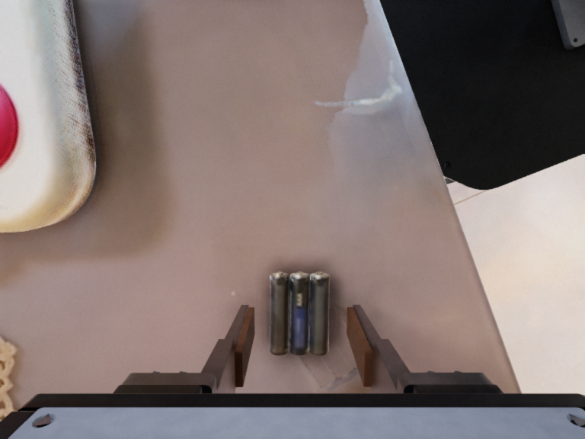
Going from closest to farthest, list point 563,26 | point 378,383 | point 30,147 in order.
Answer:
point 378,383, point 30,147, point 563,26

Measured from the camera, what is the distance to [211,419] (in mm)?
84

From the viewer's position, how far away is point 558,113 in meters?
0.635

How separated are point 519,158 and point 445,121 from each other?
0.484 ft

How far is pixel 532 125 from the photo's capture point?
2.093 ft

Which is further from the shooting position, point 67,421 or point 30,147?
point 30,147

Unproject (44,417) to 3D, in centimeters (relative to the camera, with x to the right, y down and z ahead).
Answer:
(-5.7, 4.6, 8.5)

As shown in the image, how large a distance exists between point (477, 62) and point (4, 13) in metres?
0.667

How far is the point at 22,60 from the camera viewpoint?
15.1cm

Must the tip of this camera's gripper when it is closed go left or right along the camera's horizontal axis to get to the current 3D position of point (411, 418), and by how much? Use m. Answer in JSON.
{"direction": "right", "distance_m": 0.023}

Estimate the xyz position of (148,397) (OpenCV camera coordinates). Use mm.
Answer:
(-36, 44, 92)

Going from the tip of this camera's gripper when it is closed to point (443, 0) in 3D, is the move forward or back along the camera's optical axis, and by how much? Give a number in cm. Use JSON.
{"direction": "forward", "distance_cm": 42.0}

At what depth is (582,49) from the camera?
620 mm

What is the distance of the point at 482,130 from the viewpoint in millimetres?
639

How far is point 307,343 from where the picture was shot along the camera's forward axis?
195 millimetres

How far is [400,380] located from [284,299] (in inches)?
3.60

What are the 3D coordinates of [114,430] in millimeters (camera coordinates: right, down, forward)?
(-39, 46, 81)

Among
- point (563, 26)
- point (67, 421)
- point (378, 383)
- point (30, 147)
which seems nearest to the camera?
point (67, 421)

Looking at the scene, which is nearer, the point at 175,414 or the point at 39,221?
the point at 175,414

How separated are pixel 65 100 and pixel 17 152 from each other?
0.097 ft

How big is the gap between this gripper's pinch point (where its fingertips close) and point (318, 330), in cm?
1.1

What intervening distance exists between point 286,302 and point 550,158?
0.662 meters

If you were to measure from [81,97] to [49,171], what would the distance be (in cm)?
4.0

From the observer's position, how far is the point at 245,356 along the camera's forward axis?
0.500 ft

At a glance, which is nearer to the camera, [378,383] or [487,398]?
[487,398]

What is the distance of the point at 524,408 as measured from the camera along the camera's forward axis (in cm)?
8.8

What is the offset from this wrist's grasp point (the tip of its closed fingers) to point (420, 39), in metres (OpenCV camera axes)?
(0.210, -0.355, 0.429)
